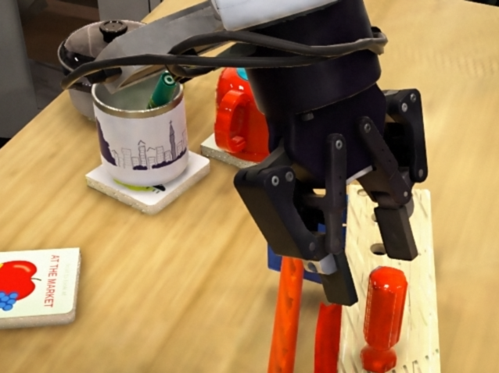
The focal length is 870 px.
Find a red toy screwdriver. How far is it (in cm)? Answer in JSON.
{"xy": [389, 308], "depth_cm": 54.9}
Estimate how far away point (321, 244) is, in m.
0.504
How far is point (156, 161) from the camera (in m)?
0.876
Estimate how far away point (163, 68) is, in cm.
52.5
